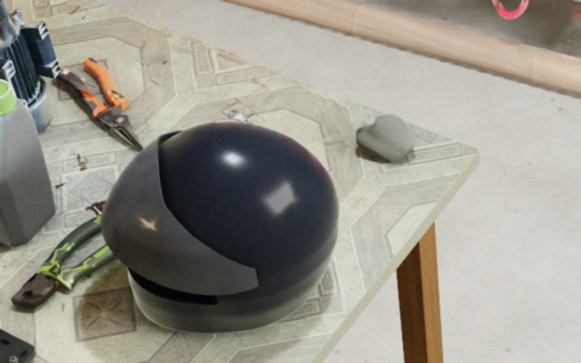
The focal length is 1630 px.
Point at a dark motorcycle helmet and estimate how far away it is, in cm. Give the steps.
Location: (252, 249)
Endpoints: (114, 254), (338, 200)
Span in the image = √((338 − 114)² + (254 − 200)²) = 230 px
Actual span ≈ 29.6 cm
Distance = focal length × actual span ÷ span in the image = 1630 × 29.6 ÷ 230 = 209.8 cm
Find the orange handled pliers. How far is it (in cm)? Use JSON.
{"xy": [83, 92], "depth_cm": 253.7}
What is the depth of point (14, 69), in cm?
238.4
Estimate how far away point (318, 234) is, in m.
2.085
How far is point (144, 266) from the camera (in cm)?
207.2
